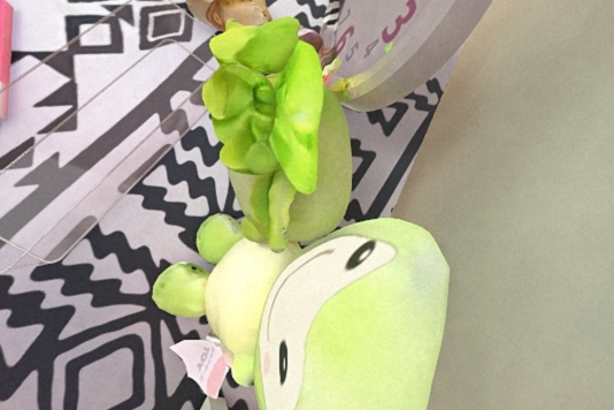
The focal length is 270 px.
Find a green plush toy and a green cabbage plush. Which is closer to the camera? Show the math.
Green plush toy: at (351, 404), depth ≈ 13.0 cm
Green cabbage plush: at (304, 187), depth ≈ 17.2 cm
Depths: 13.0 < 17.2
Answer: green plush toy
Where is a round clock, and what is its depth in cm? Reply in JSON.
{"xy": [414, 16], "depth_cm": 22.7}
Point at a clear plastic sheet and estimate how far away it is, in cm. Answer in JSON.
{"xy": [151, 59], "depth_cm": 30.7}
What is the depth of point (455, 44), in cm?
21.1
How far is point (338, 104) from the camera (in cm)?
26.7
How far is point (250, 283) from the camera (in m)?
0.218
